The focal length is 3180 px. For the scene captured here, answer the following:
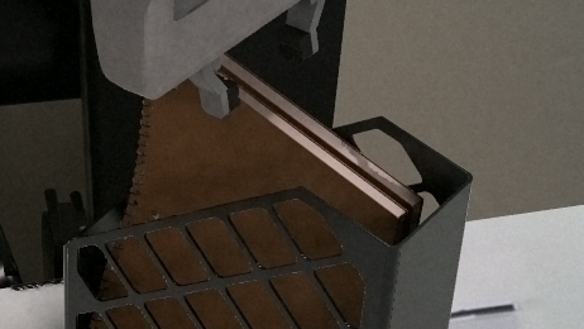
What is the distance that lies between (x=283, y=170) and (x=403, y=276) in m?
0.122

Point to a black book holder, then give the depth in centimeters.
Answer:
(402, 316), 177.9 centimeters

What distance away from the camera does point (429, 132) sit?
3174 mm

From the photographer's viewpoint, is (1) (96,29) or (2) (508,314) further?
(2) (508,314)

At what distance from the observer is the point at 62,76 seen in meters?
2.629

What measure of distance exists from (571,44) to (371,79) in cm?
21.6

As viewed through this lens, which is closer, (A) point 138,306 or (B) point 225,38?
(B) point 225,38

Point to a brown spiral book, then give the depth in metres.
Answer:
(263, 95), 1.830 metres

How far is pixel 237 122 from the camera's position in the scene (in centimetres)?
184.0

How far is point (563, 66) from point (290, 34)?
144.8 centimetres

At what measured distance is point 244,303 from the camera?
191.7 centimetres

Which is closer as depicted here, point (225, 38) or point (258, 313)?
point (225, 38)

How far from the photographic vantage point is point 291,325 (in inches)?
72.00

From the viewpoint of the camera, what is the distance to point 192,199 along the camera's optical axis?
191.0cm

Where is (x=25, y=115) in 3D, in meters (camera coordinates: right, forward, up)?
(-0.264, 3.154, 0.048)

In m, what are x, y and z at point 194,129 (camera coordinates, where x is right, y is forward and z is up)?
(-0.058, 1.875, 0.021)

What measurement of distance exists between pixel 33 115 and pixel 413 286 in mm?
1430

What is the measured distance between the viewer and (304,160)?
1.812 meters

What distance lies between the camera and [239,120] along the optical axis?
72.36 inches
